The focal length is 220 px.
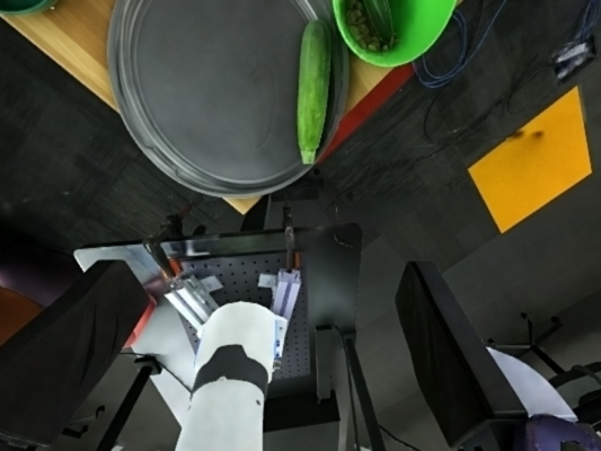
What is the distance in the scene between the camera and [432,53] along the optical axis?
0.97 metres

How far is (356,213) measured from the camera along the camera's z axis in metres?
1.30

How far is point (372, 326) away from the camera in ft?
5.76

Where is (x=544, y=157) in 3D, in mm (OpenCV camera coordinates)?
(1435, -398, 1216)

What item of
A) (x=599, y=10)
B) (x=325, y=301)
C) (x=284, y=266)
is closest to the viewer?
(x=284, y=266)

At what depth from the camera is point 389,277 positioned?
1540 mm

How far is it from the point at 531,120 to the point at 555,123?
0.507 feet

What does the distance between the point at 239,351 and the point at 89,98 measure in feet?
4.09

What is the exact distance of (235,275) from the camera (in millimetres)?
490

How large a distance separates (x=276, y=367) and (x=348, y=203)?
972mm

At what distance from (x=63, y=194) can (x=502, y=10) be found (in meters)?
2.21

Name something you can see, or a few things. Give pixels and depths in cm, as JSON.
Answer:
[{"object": "green bowl", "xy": [409, 15], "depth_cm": 31.2}, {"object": "long green vegetable", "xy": [310, 130], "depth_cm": 34.4}, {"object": "small brownish-green ovals", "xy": [353, 17], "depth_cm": 30.8}]

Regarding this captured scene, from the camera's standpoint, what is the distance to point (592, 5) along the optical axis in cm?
91.3

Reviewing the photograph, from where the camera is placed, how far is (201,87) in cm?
34.5

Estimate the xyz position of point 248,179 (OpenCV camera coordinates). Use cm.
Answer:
(-9.3, -8.4, 41.2)

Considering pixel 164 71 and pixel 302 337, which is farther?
pixel 302 337

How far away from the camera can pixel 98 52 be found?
0.32 metres
